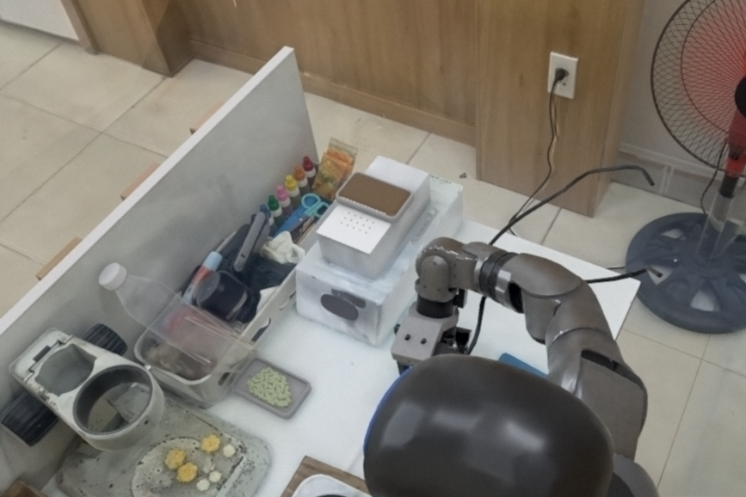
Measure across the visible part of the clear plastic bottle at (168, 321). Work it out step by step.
Real size ≈ 5.3 cm
Endpoints: (159, 335), (183, 299)
Size in the image = √((183 − 159)² + (335 − 299)²) = 43 px
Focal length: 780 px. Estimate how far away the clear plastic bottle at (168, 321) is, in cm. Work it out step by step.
Depth = focal length × real size / size in the image = 780 × 5.3 / 43 = 96.1 cm
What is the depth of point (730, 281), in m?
1.964
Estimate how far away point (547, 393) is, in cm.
43.3
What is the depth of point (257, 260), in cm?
111.3
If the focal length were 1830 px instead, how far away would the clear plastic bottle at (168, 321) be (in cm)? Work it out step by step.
Depth = focal length × real size / size in the image = 1830 × 5.3 / 43 = 225.6 cm
